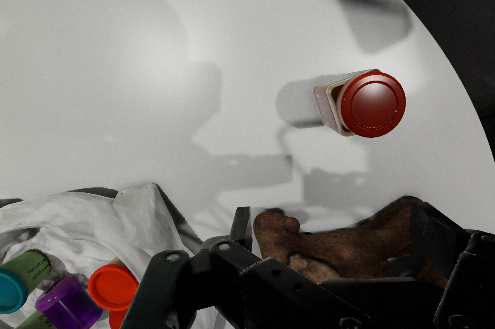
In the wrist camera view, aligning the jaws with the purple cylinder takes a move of 26 cm left and 16 cm down.
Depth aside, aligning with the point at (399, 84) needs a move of 5 cm right and 7 cm up.
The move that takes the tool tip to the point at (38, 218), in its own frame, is 25 cm left, 6 cm down and 10 cm forward.
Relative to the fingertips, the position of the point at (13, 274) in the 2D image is lower.
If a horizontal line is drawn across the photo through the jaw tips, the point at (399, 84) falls above it.
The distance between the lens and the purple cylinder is 32 cm.
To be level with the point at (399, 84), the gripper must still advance 5 cm.
